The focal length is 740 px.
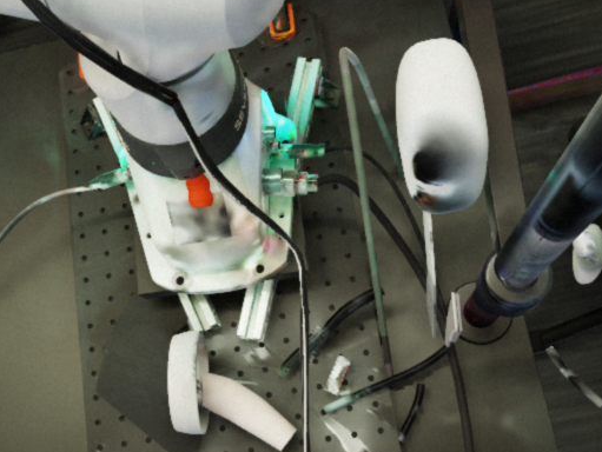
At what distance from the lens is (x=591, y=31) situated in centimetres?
160.6

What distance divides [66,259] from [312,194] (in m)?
0.28

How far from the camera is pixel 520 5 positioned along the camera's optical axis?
64.56 inches

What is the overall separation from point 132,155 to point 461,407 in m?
0.39

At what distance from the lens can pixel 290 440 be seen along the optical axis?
2.331 ft

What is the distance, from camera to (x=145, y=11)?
0.40 metres

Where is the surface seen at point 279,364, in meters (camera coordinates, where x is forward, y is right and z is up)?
(0.733, -0.021, -0.139)

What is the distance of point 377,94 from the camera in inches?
32.23

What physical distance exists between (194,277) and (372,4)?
1.246 feet

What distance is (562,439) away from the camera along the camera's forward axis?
1.38 m

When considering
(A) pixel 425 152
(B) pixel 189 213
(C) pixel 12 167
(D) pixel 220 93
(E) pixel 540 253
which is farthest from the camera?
(C) pixel 12 167

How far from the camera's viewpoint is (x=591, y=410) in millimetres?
1392

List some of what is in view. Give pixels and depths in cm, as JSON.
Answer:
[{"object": "white disc", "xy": [186, 347], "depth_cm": 65.7}]

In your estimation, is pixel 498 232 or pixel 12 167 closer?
pixel 498 232

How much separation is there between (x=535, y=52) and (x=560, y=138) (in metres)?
0.20

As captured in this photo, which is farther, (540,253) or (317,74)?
(317,74)

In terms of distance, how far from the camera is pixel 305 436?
0.63 meters

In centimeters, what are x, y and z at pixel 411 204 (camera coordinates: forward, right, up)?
(77.9, 11.5, 2.3)
